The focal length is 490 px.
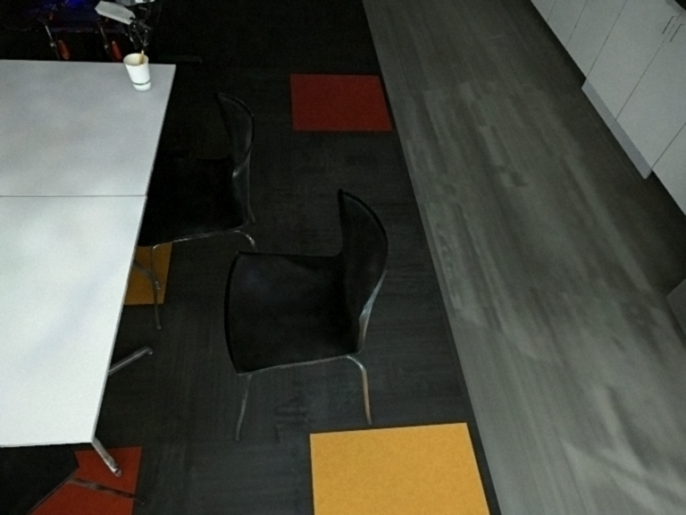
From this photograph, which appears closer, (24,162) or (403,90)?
(24,162)

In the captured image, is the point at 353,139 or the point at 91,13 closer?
the point at 91,13

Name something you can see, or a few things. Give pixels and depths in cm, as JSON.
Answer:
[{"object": "white paper cup", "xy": [132, 60], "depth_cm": 185.0}, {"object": "black chair", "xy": [180, 202], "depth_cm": 193.5}]

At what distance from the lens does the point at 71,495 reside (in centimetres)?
165.2

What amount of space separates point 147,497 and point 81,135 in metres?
1.26

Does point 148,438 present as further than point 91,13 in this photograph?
No

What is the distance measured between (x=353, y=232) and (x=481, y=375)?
90.4 cm

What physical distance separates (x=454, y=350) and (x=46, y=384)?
5.009 feet

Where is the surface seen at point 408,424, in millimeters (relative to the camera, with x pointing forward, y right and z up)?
(1900, 254, -645)

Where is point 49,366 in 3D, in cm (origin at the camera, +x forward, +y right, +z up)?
(117.4, -70.3, -26.0)

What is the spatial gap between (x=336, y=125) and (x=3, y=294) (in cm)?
214.1

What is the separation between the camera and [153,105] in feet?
6.00

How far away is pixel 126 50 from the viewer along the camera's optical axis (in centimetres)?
335.5

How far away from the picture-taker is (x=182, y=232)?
1794 mm

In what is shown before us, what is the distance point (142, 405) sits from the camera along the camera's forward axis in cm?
186.1

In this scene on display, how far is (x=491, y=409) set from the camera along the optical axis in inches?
77.36

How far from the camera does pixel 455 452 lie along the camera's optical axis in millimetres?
1845

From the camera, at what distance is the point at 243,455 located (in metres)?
1.78
